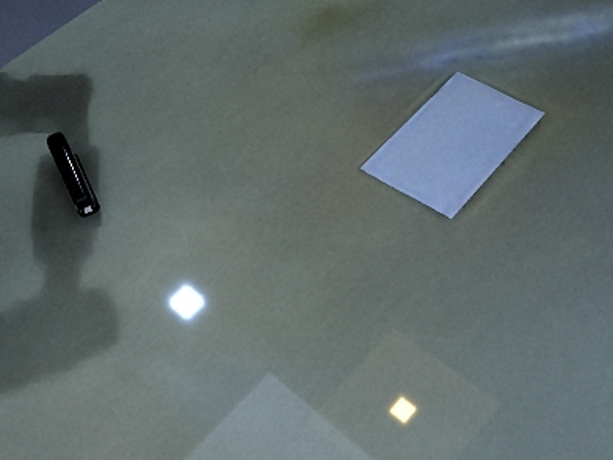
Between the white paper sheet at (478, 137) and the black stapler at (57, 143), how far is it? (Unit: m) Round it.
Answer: 0.55
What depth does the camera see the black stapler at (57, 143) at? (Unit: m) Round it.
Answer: 1.02
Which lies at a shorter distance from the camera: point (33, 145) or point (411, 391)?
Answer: point (411, 391)
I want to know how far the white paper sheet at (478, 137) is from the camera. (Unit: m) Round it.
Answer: 1.00
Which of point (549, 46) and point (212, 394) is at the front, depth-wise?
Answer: point (212, 394)
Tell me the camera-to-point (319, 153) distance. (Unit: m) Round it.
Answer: 1.02
